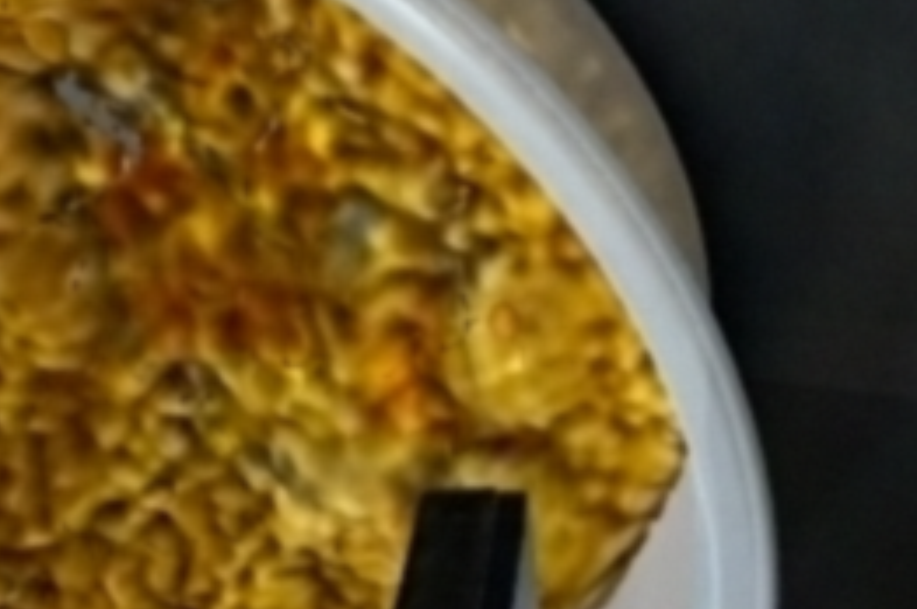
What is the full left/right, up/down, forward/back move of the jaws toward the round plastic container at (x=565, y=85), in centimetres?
left: 1.2, then up: 2.5, then forward: 2.4
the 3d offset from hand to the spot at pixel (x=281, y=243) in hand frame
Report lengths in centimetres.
left: 4.0, then up: 0.0, then forward: 4.4
